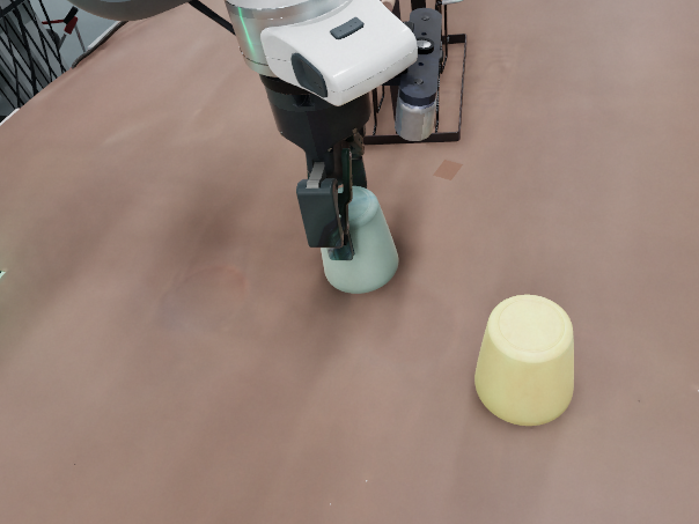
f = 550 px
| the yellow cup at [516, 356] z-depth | 37 centimetres |
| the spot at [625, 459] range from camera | 40 centimetres |
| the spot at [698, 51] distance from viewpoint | 69 centimetres |
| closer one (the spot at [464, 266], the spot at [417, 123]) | The spot at [417, 123] |
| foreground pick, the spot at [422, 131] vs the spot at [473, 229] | The spot at [422, 131] |
